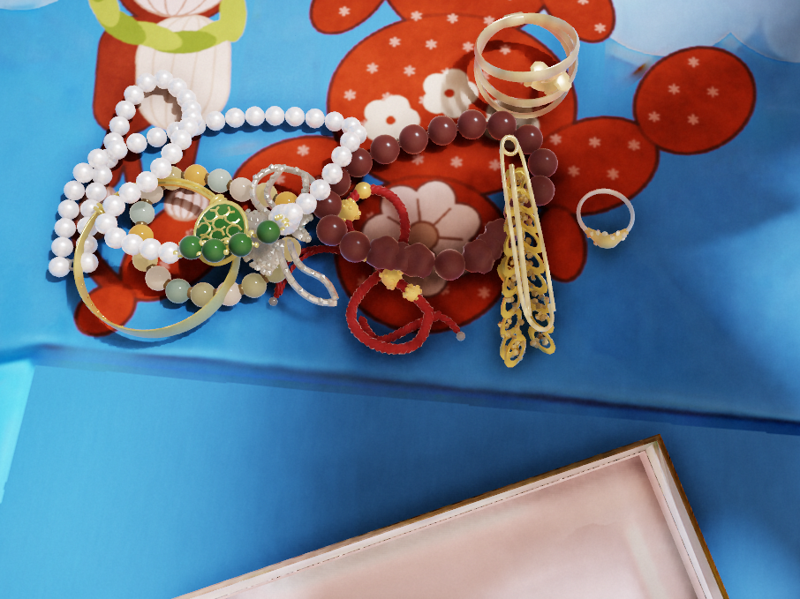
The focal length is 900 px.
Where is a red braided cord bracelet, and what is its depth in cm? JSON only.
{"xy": [381, 341], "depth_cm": 31.6}
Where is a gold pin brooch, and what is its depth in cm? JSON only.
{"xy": [513, 175], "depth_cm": 32.5}
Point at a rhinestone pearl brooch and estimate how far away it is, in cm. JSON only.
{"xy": [267, 258], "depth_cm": 32.1}
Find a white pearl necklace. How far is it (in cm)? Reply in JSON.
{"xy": [210, 244], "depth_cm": 30.8}
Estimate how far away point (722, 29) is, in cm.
36.2
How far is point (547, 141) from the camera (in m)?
0.35
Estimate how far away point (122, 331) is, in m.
0.32
